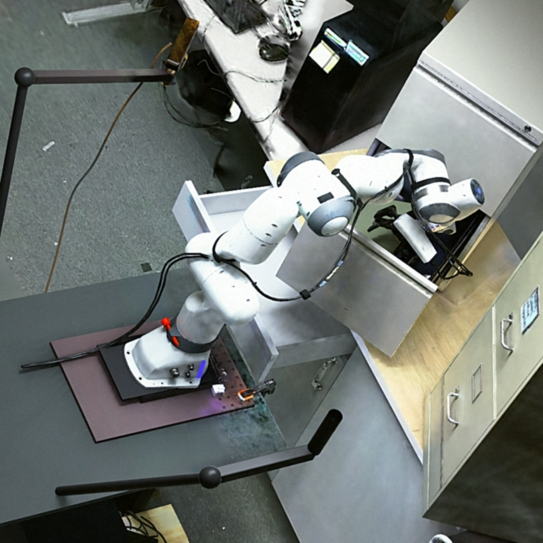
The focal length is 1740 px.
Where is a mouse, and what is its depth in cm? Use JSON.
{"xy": [282, 54], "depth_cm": 549.0}
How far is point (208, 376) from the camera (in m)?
4.442
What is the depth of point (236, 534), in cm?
522.8
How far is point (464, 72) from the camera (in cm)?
442.0
